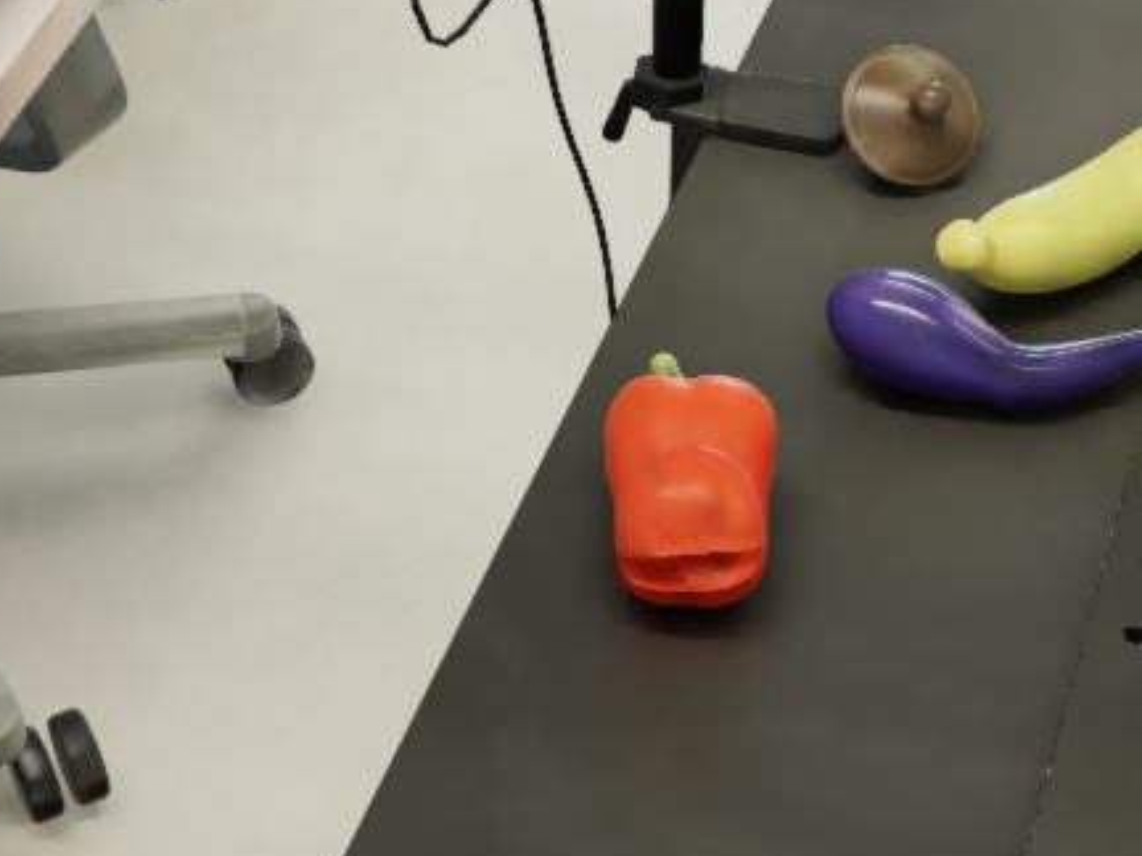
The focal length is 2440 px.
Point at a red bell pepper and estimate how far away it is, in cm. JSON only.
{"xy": [720, 474], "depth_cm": 65.1}
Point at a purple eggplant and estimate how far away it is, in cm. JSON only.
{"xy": [939, 331], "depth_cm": 70.2}
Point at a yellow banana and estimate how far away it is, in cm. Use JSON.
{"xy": [1037, 225], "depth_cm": 72.4}
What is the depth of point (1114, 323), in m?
0.738
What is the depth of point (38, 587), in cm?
166.0
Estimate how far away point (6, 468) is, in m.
1.746
